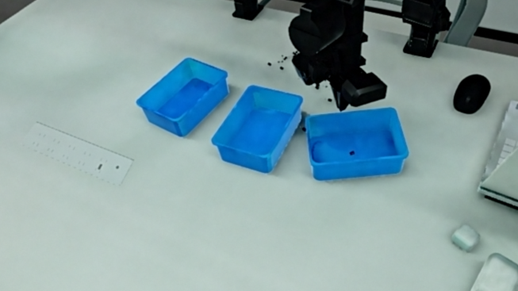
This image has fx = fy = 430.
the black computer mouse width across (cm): 5.9
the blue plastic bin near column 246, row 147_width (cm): 12.8
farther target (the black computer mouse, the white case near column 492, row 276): black computer mouse
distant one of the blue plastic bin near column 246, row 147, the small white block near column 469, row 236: blue plastic bin
